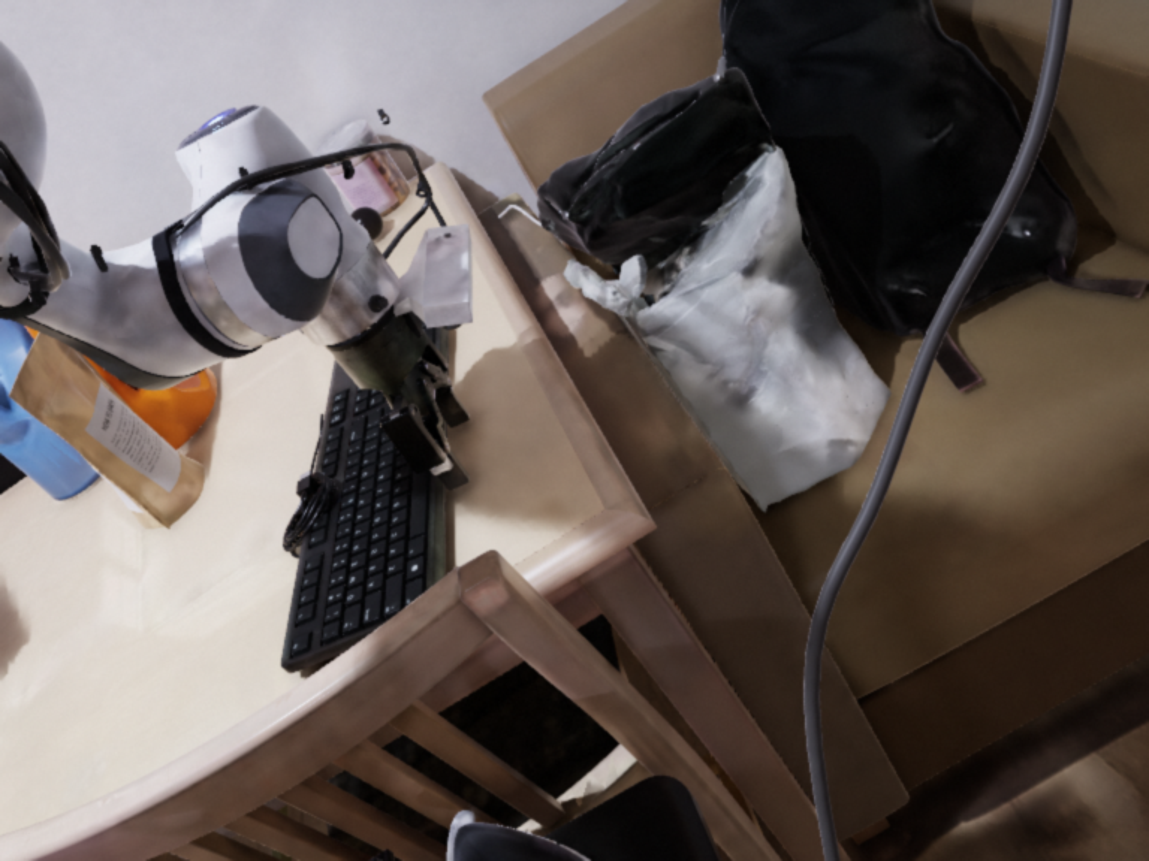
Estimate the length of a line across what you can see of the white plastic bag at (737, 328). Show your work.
Real size ≈ 30.4 cm
Edge pixels: (687, 239), (822, 479)
Apparent size = √((822 - 687)² + (479 - 239)²) = 275 px
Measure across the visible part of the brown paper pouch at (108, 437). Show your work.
Real size ≈ 22.2 cm
Edge pixels: (25, 360), (188, 510)
Apparent size = √((188 - 25)² + (510 - 360)²) = 222 px
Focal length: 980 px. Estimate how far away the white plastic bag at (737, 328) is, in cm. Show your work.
Distance = focal length × real size / apparent size = 980 × 30.4 / 275 = 108.3 cm
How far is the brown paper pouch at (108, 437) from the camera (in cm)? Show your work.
Distance = focal length × real size / apparent size = 980 × 22.2 / 222 = 98.0 cm
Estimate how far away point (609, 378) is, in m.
1.003
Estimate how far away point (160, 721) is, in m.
0.837
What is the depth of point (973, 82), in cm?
110.5
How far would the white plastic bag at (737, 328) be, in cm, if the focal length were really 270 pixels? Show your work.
Distance = focal length × real size / apparent size = 270 × 30.4 / 275 = 29.8 cm
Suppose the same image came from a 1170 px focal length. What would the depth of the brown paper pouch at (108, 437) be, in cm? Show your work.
Distance = focal length × real size / apparent size = 1170 × 22.2 / 222 = 117.0 cm
